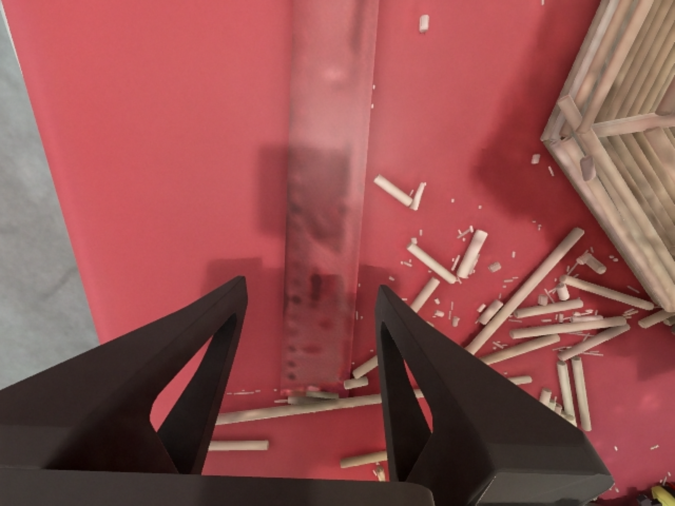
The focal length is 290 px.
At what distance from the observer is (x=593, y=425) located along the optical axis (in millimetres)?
189

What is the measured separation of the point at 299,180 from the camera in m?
0.14

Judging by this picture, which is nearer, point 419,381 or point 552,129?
point 419,381

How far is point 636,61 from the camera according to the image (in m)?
0.12

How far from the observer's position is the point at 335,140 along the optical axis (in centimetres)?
13.7

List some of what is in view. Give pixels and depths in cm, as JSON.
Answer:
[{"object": "clear red ruler", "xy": [325, 81], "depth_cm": 13.0}, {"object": "wooden stick", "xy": [378, 455], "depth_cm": 18.6}]

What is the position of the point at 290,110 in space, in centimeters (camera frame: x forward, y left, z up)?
(13.3, 2.2, 6.6)

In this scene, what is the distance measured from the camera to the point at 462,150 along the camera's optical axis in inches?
5.59

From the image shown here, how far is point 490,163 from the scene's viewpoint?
144 millimetres

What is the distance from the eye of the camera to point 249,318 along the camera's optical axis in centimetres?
16.3

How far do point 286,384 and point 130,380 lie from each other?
13.3 centimetres

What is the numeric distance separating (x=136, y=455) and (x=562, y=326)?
0.655 feet

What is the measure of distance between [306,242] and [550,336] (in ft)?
0.49

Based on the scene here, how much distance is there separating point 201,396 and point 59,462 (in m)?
0.06

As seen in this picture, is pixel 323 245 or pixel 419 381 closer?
pixel 419 381

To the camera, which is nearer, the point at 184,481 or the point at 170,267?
the point at 184,481

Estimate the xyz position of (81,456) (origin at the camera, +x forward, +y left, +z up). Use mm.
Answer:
(43, 38, -30)

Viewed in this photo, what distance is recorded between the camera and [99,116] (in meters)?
0.13
